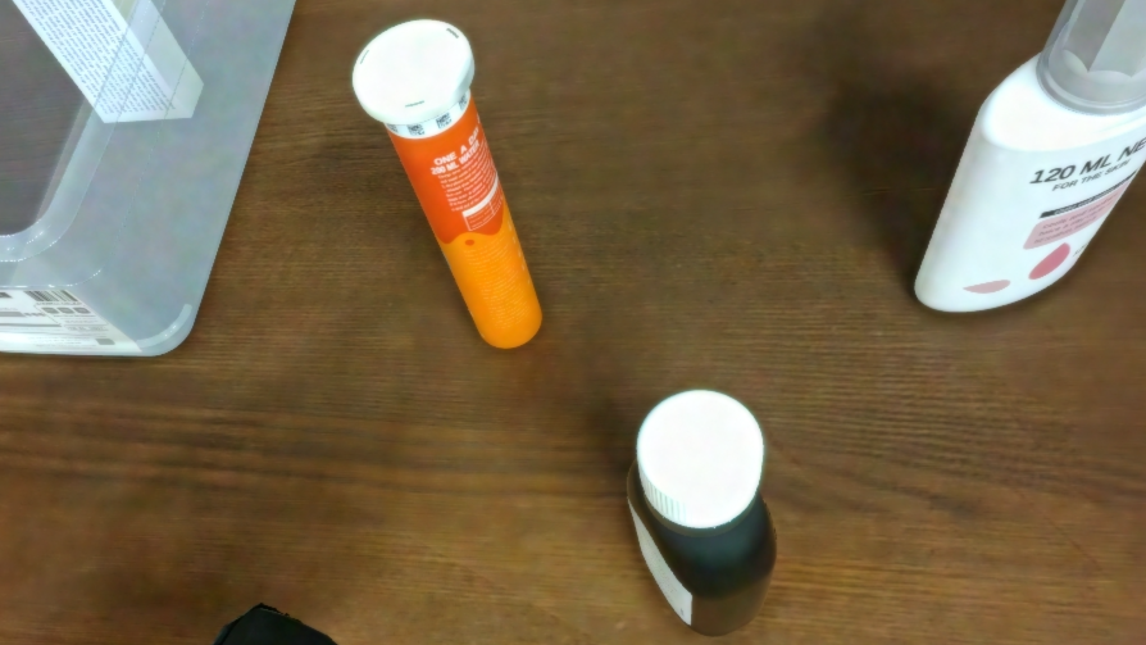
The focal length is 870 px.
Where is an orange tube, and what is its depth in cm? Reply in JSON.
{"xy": [450, 160], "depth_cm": 25.8}
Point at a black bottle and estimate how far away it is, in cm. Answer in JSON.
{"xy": [680, 554], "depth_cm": 23.5}
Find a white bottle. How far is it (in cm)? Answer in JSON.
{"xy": [1053, 169], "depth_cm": 24.9}
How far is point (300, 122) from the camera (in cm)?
43.6
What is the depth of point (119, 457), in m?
0.377
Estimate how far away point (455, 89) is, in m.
0.234
